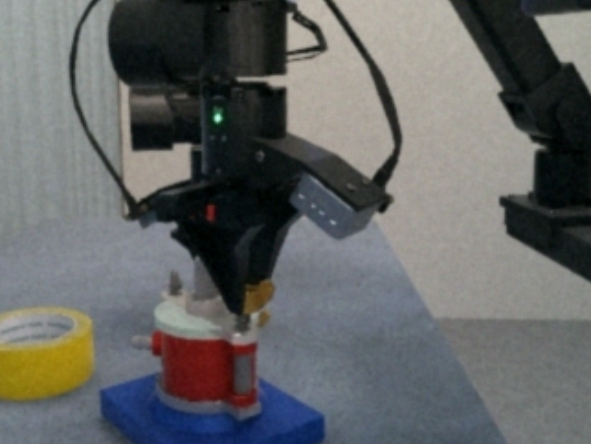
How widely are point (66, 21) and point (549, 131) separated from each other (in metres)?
1.11

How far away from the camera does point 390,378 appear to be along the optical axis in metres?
0.67

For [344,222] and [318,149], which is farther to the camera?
[318,149]

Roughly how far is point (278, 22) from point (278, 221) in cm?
13.5

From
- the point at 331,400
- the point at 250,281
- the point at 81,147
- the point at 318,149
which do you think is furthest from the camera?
the point at 81,147

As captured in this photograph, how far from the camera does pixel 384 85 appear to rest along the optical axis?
0.45m

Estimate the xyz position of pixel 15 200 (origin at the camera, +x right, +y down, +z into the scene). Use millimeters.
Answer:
(-492, -37, 1229)

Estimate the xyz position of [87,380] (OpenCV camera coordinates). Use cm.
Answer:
(-19.0, 14.5, 64.7)

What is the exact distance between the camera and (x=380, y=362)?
706 millimetres

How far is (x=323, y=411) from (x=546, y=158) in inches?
14.93

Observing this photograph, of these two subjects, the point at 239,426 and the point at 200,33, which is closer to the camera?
the point at 200,33

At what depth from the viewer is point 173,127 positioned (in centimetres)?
68.4

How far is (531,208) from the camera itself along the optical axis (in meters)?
0.80

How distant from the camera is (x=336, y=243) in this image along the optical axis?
3.722 feet

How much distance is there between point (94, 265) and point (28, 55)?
0.49 m

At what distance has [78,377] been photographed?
0.63m

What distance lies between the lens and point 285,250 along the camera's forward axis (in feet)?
3.57
